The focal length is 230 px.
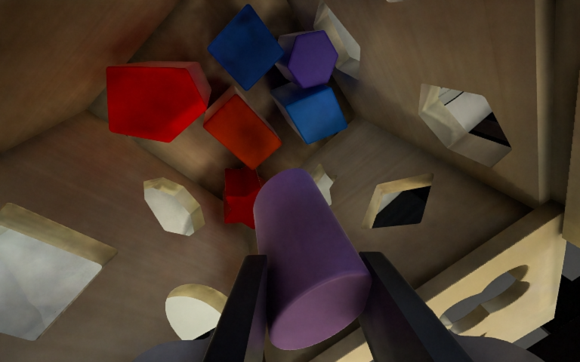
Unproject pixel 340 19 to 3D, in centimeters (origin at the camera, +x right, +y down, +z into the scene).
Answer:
(2.0, -6.5, 9.1)

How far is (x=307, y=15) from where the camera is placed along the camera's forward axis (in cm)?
11.5

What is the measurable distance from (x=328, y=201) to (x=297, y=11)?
0.152 m

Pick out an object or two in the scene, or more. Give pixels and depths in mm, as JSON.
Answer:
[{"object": "purple hexagon block", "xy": [307, 63], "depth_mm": 109}, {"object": "purple oval block", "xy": [310, 247], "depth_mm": 60}, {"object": "blue square block", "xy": [242, 47], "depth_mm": 99}, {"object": "orange oblong block", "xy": [221, 118], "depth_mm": 117}, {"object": "red pentagon block", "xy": [167, 103], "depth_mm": 86}]

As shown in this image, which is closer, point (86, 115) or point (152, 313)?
point (152, 313)

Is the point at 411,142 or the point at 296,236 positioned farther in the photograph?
the point at 411,142

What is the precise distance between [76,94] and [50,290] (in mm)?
122

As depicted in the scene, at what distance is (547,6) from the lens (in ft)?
0.125

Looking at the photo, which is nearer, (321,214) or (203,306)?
(321,214)

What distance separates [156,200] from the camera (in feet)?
0.532

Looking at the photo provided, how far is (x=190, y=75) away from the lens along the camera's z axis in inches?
3.35

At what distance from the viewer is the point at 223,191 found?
17.2cm

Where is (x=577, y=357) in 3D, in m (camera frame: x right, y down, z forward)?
(0.173, 0.107, 0.137)

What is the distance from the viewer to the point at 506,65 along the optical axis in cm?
4.9

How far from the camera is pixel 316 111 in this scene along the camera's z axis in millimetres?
116

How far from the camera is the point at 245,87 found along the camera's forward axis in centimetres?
10.8

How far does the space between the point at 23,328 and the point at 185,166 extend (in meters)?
0.121

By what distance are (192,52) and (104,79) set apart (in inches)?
1.76
